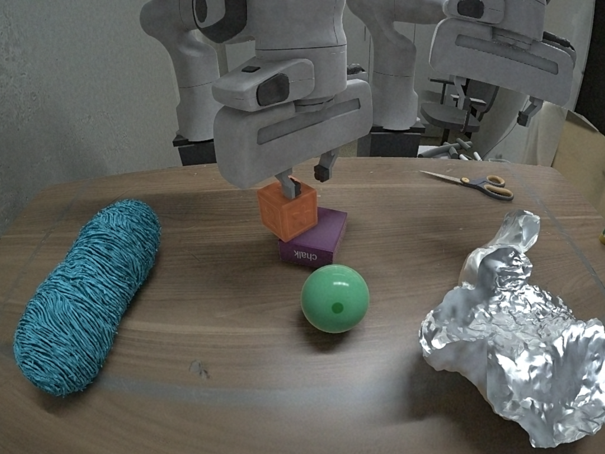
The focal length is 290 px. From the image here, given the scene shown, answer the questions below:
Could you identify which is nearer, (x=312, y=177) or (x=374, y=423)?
(x=374, y=423)

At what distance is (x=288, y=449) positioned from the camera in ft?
0.670

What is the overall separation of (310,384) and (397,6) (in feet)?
2.383

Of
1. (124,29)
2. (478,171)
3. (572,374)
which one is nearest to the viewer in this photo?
(572,374)

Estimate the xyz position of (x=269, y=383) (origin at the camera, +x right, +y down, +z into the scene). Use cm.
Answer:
(-3.3, 15.5, 25.5)

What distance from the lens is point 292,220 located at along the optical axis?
0.345 metres

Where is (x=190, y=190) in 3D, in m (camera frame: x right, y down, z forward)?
(-0.214, -0.071, 0.521)

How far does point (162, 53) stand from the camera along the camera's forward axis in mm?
1274

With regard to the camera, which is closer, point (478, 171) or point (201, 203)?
point (201, 203)

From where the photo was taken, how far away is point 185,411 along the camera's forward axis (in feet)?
0.750

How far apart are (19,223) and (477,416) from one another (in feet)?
3.093

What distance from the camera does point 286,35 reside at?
20.2cm

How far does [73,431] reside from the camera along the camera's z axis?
0.616 ft

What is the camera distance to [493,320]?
0.917ft

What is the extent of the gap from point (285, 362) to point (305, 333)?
0.040 m

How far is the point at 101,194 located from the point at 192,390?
507 mm

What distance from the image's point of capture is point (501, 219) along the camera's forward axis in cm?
42.8

